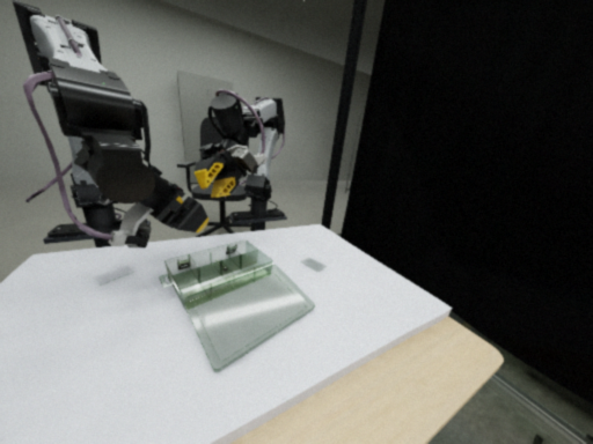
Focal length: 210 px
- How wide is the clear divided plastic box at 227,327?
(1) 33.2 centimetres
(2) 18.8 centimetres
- (2)
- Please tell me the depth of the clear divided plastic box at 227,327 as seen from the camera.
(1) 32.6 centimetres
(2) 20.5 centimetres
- (1)
